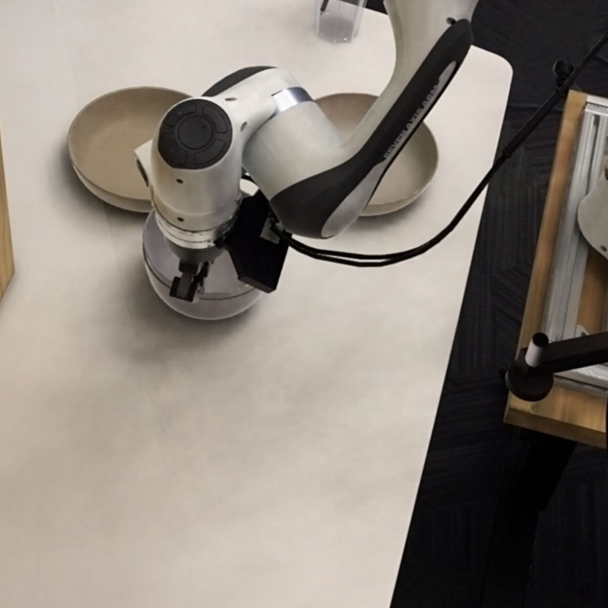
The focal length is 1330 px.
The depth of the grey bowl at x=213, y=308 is 1.62 m.
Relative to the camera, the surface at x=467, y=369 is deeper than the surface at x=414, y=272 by 0.81 m.
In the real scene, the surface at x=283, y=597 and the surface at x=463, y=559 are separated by 0.92 m, point to point.
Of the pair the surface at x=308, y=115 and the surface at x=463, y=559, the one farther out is the surface at x=463, y=559.
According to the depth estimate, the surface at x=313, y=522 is 1.51 m from the camera.
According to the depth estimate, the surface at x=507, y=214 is 2.84 m from the camera.
